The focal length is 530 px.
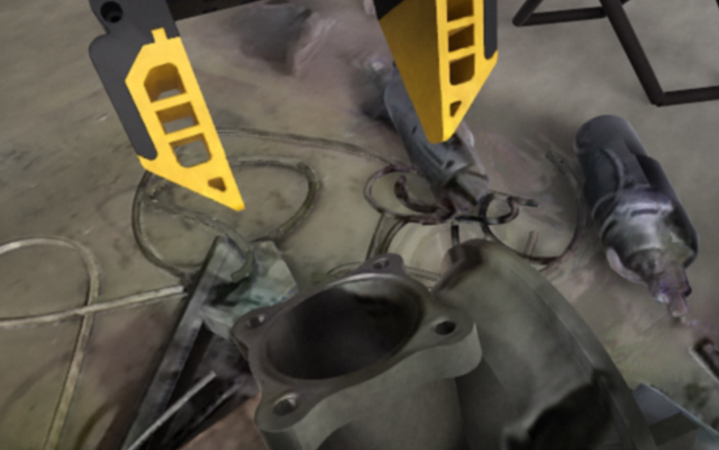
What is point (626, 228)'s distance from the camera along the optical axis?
465 millimetres

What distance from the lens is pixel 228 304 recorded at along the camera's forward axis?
455 millimetres

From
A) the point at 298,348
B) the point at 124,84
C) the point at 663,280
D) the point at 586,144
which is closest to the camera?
the point at 124,84

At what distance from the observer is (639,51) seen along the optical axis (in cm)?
62.0

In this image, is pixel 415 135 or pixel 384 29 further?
pixel 415 135

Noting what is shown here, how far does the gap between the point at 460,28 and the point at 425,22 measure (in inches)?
0.51

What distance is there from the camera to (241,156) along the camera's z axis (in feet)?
2.014

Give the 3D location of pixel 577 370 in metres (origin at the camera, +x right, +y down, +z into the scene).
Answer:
(0.073, 0.049, 0.180)

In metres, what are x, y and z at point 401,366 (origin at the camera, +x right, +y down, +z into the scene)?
(0.013, 0.044, 0.168)

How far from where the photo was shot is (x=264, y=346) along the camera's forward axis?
196mm

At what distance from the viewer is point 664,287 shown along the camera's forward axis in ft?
1.446

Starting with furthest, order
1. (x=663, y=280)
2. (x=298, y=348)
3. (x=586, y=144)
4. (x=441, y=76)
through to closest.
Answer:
(x=586, y=144), (x=663, y=280), (x=298, y=348), (x=441, y=76)

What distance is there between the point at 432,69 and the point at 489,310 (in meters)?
0.094

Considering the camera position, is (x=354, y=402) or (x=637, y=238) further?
(x=637, y=238)

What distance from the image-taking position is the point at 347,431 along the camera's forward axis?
0.171 metres

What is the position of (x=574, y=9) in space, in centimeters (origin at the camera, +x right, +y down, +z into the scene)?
(32.9, -32.9, 80.2)

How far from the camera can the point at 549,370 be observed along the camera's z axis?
182mm

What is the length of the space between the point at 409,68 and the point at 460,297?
0.314 ft

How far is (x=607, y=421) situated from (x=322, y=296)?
0.113 meters

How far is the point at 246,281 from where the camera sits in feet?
1.538

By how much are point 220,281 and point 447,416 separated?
32.1 cm

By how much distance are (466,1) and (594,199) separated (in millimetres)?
378

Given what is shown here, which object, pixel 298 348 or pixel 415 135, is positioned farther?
pixel 415 135
